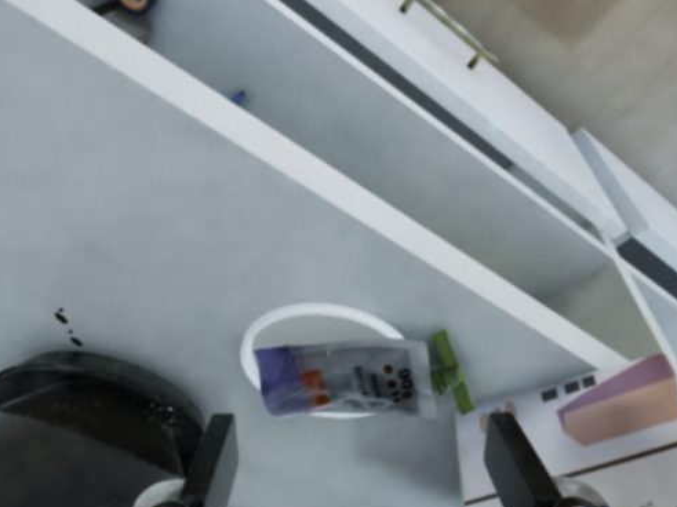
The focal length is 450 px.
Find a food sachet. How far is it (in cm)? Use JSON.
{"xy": [350, 389], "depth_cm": 29.1}
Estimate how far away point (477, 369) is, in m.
0.295
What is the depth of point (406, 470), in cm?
39.9
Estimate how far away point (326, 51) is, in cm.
36.5
